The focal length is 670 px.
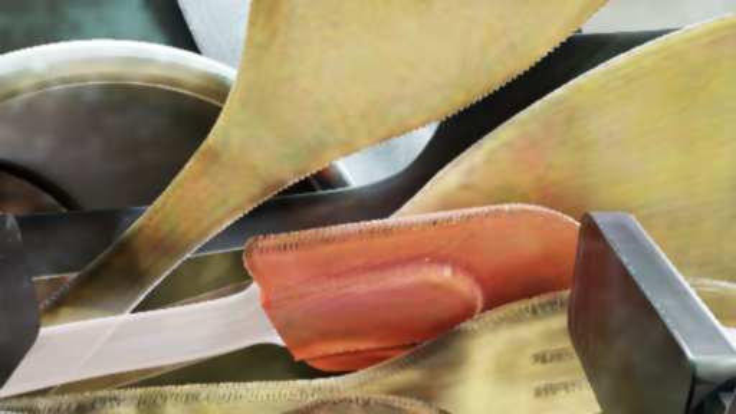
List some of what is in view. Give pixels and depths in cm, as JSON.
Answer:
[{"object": "wooden utensil", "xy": [299, 92], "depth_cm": 14.2}]

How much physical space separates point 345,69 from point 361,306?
56mm

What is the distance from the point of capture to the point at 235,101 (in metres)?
0.143

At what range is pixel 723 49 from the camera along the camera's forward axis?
13.1 cm

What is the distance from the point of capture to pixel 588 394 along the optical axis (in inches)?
6.63

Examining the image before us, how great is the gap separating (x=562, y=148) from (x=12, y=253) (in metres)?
0.111

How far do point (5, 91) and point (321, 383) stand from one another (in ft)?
0.334

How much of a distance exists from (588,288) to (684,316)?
24mm

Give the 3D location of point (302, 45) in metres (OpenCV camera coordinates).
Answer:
(-0.013, -0.033, 0.136)

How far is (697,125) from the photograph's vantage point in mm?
141

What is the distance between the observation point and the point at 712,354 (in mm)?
65

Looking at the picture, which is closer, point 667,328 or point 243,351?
point 667,328

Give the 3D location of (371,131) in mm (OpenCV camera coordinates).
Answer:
(1, -17, 148)

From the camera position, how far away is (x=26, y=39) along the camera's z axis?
275mm

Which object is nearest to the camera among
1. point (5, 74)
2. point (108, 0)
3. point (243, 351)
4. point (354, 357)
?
point (5, 74)

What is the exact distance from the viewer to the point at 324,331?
165 millimetres

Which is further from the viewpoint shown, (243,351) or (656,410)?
(243,351)

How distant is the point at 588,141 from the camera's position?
0.487ft
